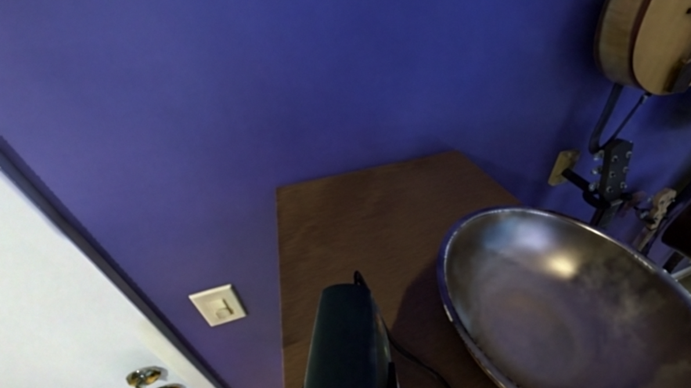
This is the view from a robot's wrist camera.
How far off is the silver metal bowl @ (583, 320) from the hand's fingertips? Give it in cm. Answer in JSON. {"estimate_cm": 24.7}
